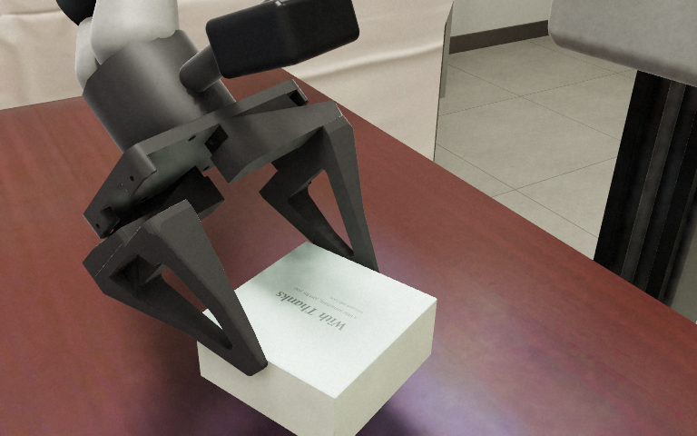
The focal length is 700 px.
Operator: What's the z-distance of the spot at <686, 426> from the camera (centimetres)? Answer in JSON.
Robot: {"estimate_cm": 39.4}
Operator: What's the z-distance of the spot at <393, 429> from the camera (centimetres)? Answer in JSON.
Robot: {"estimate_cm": 38.9}
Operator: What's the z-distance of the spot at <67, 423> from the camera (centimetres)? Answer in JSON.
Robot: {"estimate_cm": 38.8}
